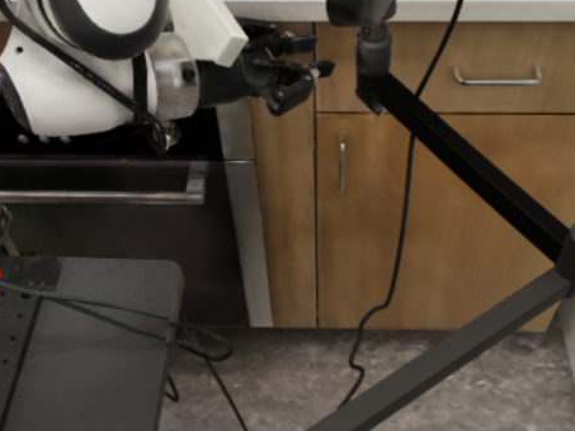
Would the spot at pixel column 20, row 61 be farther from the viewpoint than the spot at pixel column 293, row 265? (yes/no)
no
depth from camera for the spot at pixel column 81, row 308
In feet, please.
2.1 ft
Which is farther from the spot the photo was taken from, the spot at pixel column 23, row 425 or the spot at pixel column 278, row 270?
the spot at pixel column 278, row 270
